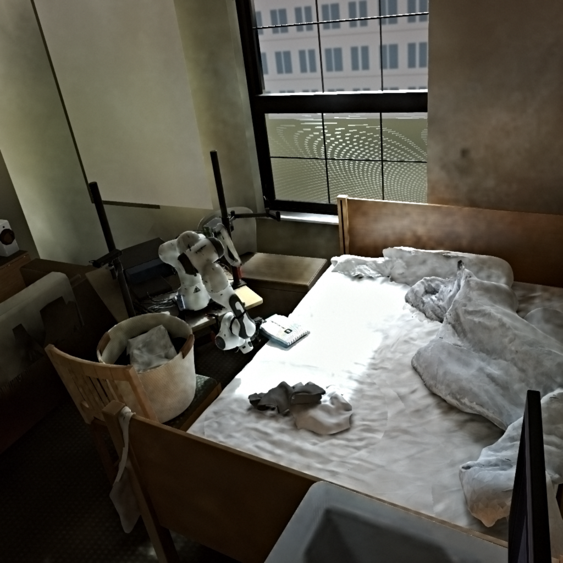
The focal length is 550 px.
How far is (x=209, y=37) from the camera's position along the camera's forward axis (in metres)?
3.486

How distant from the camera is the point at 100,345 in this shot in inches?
93.69

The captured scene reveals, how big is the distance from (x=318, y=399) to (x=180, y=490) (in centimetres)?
66.3

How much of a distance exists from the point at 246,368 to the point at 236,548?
2.794ft

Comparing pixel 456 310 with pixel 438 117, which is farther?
pixel 438 117

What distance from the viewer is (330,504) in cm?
141.5

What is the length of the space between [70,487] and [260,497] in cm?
167.0

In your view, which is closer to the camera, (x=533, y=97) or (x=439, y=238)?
(x=533, y=97)

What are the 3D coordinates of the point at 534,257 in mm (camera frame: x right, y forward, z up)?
(1441, 3158, 140)

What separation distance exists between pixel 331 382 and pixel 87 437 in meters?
1.698

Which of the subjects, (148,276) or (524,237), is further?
(148,276)

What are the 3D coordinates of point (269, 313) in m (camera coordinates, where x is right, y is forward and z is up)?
(-0.078, 3.650, -0.212)

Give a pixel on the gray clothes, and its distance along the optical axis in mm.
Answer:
(309, 393), 2342 mm

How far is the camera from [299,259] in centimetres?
372.4

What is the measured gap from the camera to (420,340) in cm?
274.1

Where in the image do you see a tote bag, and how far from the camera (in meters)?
(130, 503), 2.185 meters

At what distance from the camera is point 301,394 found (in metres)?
2.336

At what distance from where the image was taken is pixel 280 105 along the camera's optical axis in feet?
11.846

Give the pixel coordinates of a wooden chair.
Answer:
(86, 408)

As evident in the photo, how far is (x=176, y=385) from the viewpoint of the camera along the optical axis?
2.356m
